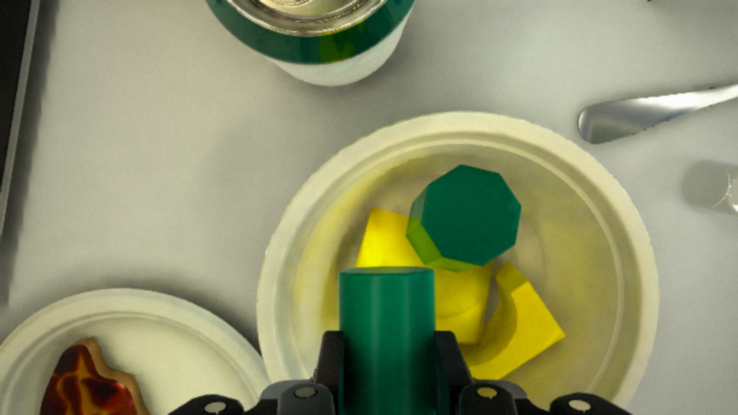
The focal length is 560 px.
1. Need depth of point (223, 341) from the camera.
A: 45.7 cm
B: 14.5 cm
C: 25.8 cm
C: 25.8 cm
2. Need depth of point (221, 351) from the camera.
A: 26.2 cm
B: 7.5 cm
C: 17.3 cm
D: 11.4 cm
A: 26.2 cm
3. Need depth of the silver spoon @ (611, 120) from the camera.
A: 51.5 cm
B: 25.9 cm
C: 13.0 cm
B: 25.9 cm
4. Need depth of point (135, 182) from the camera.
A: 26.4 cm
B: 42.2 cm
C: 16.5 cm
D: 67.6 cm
A: 26.4 cm
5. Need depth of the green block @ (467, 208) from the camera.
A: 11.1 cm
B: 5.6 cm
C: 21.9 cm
C: 21.9 cm
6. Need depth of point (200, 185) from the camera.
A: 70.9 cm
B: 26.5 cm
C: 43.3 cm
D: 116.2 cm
B: 26.5 cm
